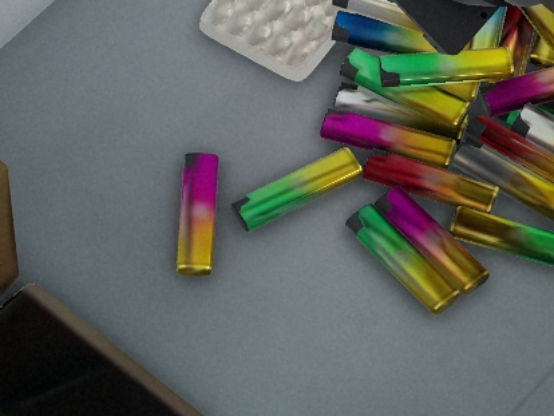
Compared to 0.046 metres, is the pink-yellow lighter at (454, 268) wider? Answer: No
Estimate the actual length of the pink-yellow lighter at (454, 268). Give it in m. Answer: Roughly 0.08 metres
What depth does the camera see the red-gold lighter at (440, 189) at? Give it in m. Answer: Roughly 1.87 metres
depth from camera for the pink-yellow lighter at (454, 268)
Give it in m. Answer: Roughly 1.84 metres
